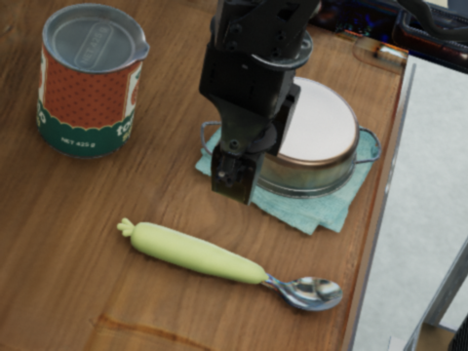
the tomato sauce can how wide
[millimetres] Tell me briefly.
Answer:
64mm, roughly.
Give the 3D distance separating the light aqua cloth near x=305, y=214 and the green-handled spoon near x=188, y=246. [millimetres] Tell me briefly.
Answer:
Straight line: 95mm.
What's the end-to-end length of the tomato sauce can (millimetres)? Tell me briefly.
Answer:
Best guess, 105mm.
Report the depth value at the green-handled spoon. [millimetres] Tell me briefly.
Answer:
About 713mm from the camera.
